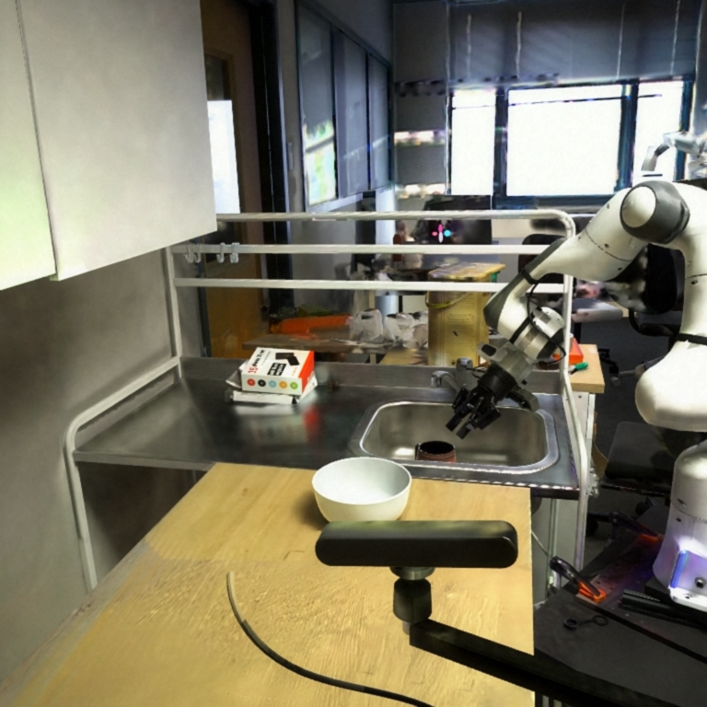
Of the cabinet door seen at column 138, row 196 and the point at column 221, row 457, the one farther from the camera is the point at column 221, row 457.
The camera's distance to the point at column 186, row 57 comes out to 1.37 meters.
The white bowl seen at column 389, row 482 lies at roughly 1.26 meters from the camera.
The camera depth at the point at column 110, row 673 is 0.85 meters.
